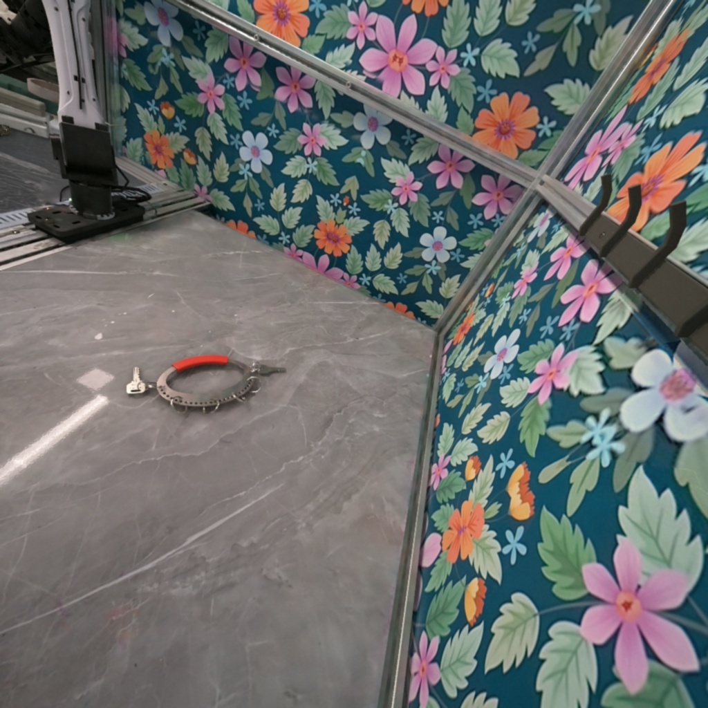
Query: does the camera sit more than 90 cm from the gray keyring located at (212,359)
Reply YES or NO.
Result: NO
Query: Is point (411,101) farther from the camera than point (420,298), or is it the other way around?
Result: point (420,298)
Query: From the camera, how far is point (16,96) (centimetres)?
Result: 77.7
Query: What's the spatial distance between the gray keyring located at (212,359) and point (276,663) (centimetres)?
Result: 37.8
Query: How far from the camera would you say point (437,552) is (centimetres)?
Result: 43.0
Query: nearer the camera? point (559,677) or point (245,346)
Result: point (559,677)
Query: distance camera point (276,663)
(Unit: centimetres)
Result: 31.1
